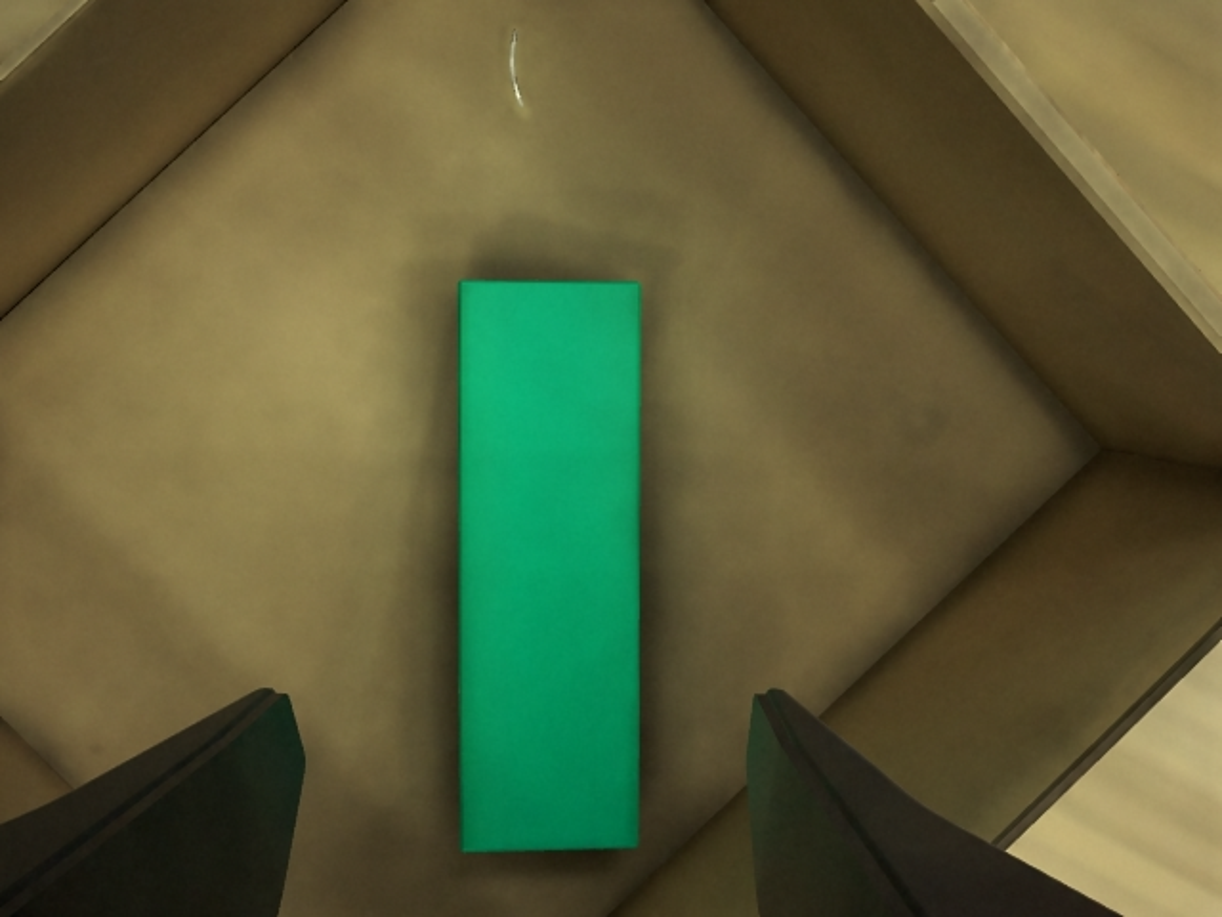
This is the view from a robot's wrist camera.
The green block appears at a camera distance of 21.8 centimeters.
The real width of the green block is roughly 2.8 centimeters.
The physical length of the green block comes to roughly 8.9 centimeters.
